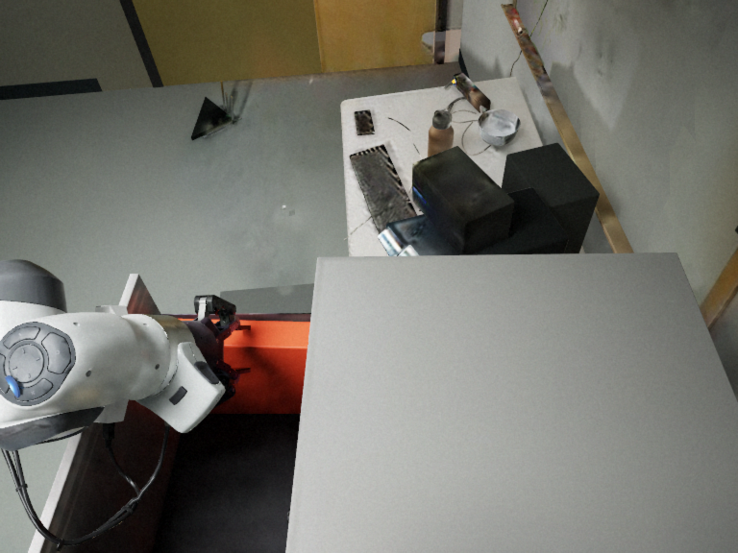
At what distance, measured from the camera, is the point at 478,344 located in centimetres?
67.4

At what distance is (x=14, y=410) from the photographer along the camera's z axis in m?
0.497

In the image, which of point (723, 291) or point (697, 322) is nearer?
point (697, 322)

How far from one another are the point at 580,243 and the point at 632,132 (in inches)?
12.77

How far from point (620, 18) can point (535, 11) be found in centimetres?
75.1

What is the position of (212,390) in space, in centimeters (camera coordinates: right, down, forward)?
(-16.0, 11.7, 59.3)

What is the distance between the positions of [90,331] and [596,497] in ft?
1.615

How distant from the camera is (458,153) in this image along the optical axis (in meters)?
1.389

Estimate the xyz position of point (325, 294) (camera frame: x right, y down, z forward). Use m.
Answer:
(-0.055, 0.022, 0.732)

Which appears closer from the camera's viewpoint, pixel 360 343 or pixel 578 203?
pixel 360 343

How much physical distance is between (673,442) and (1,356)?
63.2 cm

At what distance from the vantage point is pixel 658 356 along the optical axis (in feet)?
2.141

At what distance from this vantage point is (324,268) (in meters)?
0.759

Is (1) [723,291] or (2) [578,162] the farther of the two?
(2) [578,162]

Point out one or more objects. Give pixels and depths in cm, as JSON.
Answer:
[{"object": "keyboard", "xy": [378, 185], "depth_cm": 207.9}, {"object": "box", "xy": [487, 216], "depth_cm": 126.5}, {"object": "bowl", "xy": [502, 122], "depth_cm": 225.2}]

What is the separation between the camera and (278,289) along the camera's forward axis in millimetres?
2741

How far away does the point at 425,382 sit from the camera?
64.6cm

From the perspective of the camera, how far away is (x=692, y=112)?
4.131 ft
